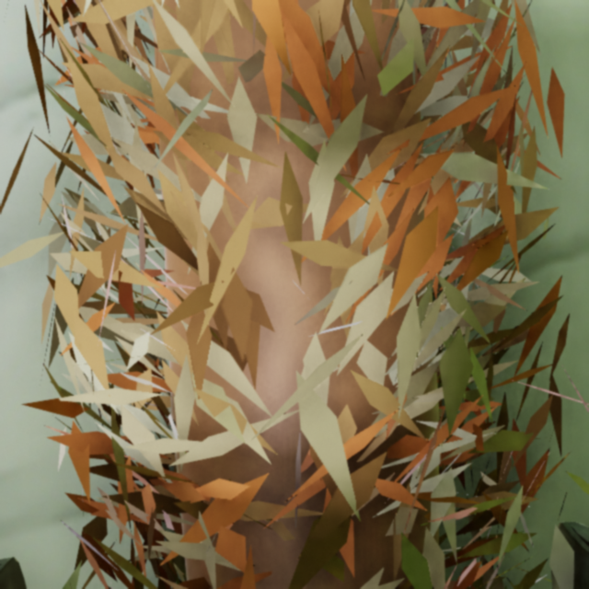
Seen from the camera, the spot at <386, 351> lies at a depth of 9.0cm.
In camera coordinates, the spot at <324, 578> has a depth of 8.6cm.
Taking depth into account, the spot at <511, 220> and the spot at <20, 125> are 11.9cm apart.
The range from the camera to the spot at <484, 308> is 8.1cm.
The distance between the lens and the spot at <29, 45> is 9.9cm.
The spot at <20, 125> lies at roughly 14.2cm from the camera.
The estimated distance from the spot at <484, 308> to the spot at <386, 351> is 1.6cm.
